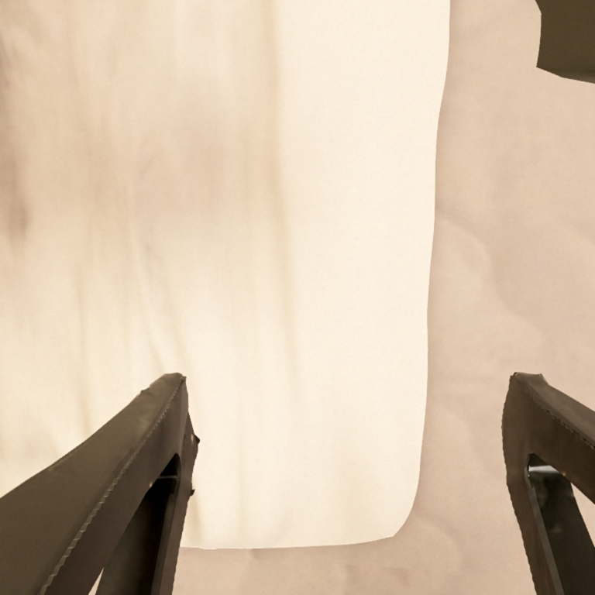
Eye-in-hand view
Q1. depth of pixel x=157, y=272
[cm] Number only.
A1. 23.7

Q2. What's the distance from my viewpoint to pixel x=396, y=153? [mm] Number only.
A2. 224

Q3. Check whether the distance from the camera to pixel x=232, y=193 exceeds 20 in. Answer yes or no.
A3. no

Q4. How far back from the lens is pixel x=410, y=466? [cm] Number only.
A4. 27.0

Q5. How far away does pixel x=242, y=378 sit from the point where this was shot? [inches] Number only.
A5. 9.9

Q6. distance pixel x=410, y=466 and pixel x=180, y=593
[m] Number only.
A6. 0.144

